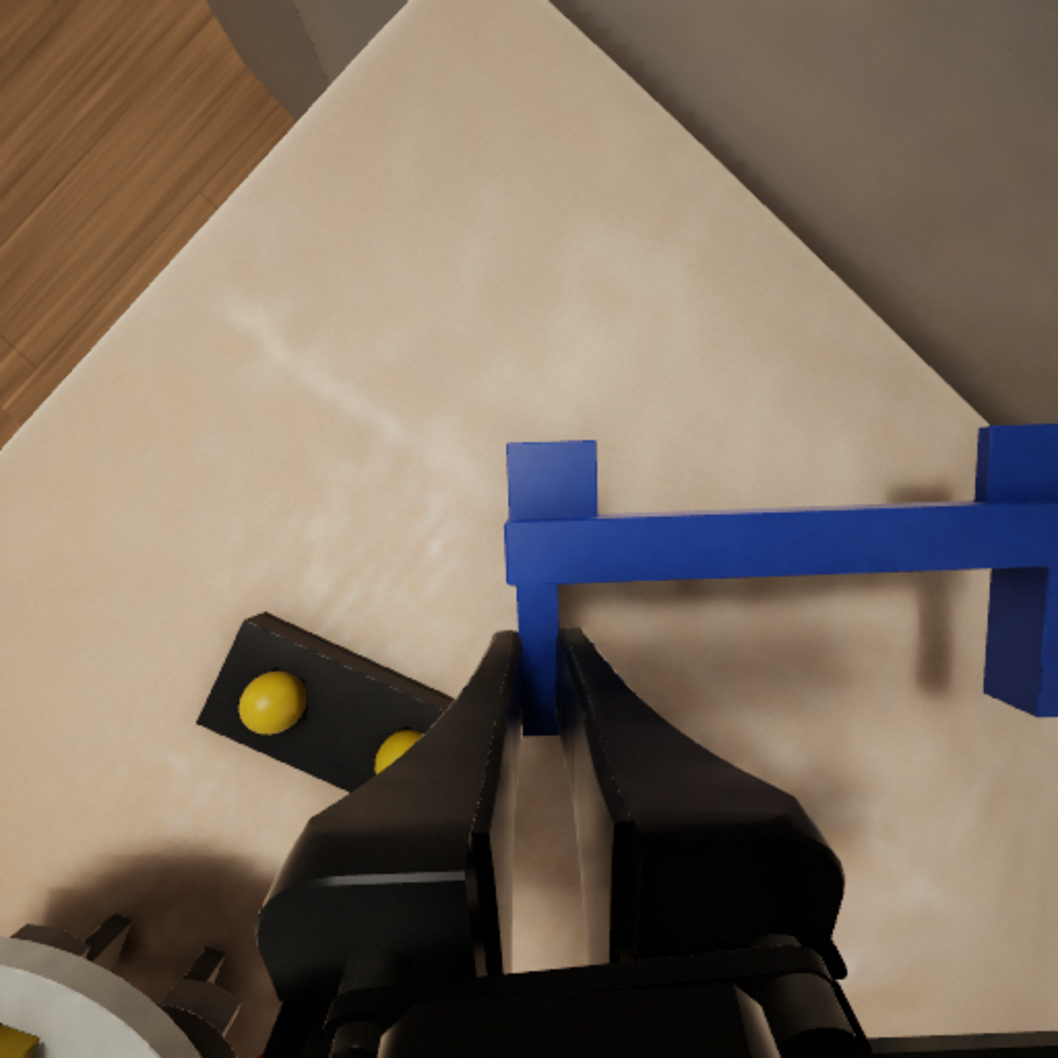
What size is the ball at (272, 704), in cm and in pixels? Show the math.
Actual span ≈ 1.7 cm
Edges: (272, 672), (272, 733)
Apparent span = 733 - 672 = 61 px
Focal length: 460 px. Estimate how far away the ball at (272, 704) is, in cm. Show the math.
Depth = focal length · actual span / apparent span = 460 · 1.7 / 61 = 12.8 cm
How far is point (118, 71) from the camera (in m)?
0.864
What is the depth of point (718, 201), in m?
0.153
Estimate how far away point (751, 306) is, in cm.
15.4
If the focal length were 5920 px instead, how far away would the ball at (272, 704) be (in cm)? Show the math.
Depth = focal length · actual span / apparent span = 5920 · 1.7 / 61 = 165.0 cm
